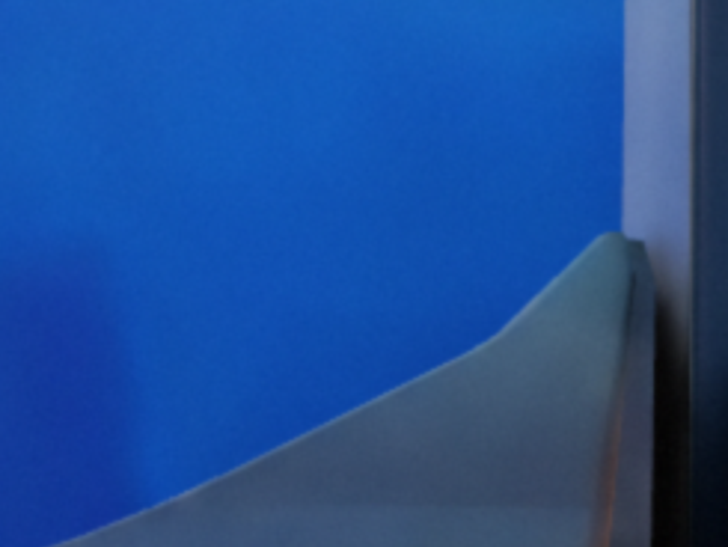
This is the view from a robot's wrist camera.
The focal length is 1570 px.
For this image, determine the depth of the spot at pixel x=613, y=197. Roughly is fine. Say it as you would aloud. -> twenty-one centimetres
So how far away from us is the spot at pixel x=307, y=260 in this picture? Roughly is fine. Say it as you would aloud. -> twenty-three centimetres
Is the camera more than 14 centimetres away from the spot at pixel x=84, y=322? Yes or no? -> yes
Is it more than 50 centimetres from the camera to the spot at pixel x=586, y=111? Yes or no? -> no
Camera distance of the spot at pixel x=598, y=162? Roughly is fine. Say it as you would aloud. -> twenty-one centimetres
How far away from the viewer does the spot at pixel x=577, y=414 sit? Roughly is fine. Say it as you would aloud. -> five centimetres
